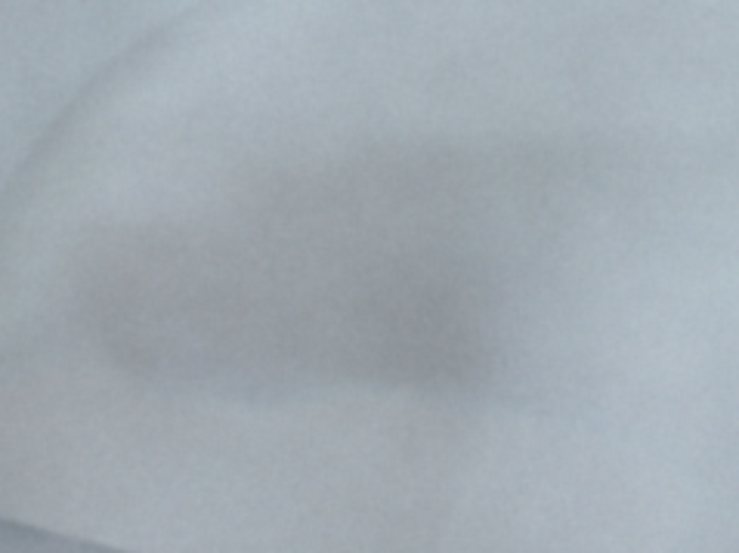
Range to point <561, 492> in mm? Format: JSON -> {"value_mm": 161}
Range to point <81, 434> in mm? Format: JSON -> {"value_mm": 162}
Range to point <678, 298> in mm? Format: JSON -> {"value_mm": 155}
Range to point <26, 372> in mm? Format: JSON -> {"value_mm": 161}
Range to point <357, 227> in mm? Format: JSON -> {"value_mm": 155}
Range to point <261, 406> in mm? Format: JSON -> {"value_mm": 160}
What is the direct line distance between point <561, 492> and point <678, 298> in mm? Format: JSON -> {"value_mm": 25}
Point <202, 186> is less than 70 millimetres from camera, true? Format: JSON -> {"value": false}
